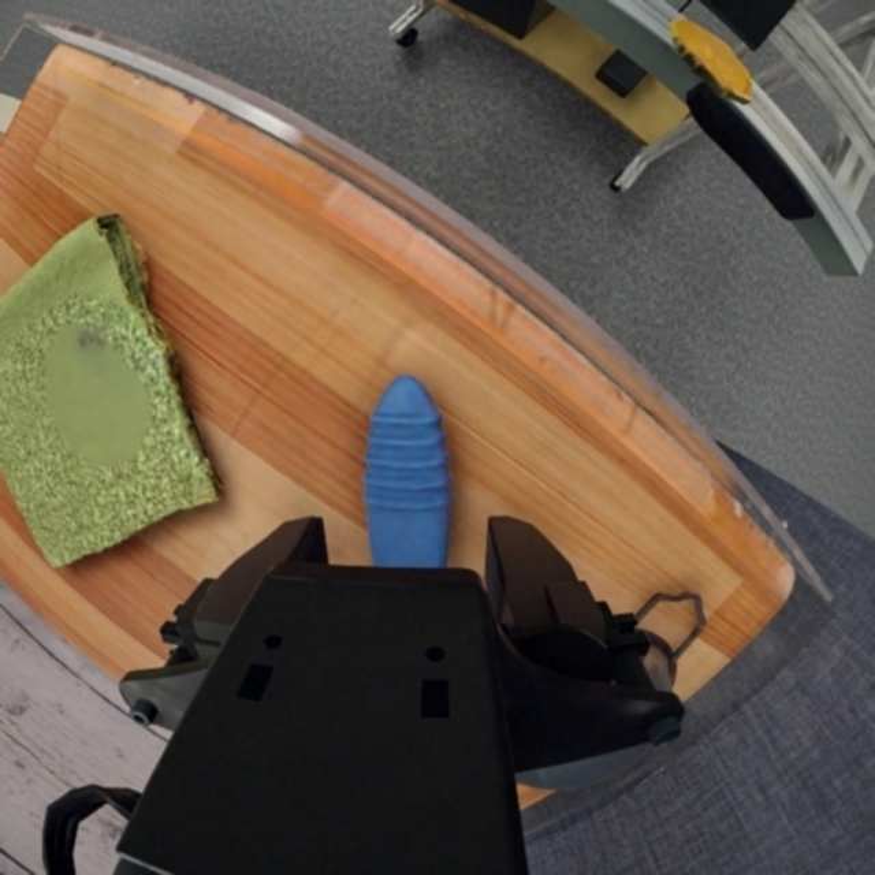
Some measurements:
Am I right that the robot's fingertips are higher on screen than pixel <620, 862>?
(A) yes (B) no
(A)
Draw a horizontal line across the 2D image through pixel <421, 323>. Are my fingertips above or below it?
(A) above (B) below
(B)
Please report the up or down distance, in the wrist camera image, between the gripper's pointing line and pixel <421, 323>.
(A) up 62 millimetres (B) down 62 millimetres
(A)
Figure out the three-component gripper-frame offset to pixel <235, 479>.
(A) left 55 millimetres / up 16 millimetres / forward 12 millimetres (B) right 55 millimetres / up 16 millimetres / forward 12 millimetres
(A)
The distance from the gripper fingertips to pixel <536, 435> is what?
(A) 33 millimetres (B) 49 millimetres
(B)
